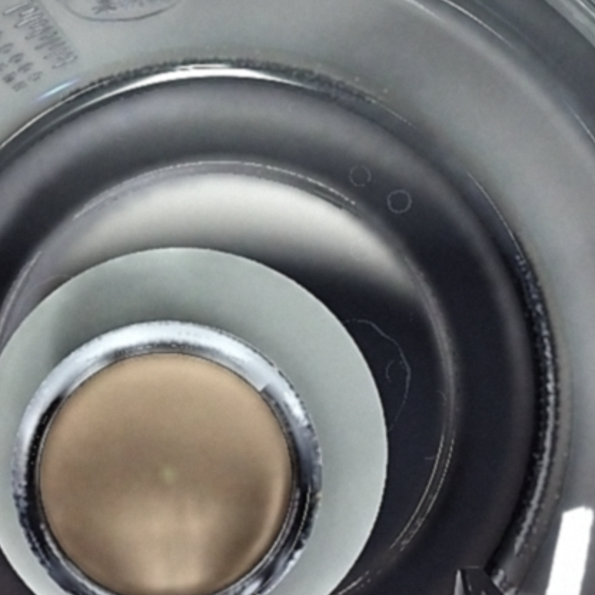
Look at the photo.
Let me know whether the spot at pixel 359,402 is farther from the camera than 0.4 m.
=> No
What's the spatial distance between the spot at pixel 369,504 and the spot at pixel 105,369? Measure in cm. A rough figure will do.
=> 5 cm
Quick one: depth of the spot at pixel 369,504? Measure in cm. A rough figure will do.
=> 18 cm
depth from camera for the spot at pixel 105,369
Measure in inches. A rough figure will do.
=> 6 in
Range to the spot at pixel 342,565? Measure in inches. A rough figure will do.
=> 7 in
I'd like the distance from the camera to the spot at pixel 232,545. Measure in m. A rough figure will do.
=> 0.15 m
